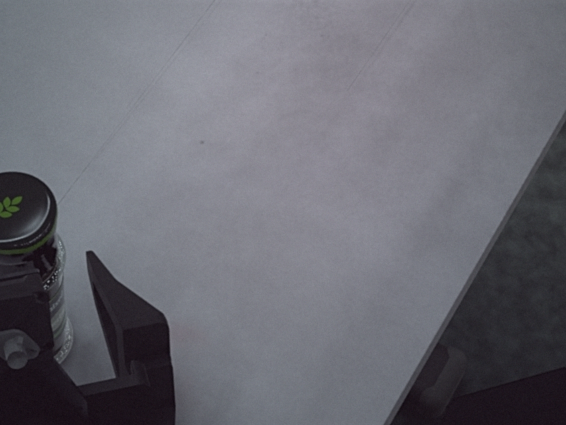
What is the Euclidean distance between the surface at (123, 390) and the surface at (184, 277)? Reply in plain English.
Answer:
About 141 mm.
What is the Euclidean distance between the surface at (462, 155) and the surface at (104, 367)? Reply in plain English.
Answer:
About 220 mm.
What is the Euclidean distance between the surface at (144, 87) and the surface at (12, 153)? Reply in plain English.
Answer:
About 80 mm.
quick q: the surface at (144, 87) under 2000 mm from the cam? Yes or no?
Answer:
yes
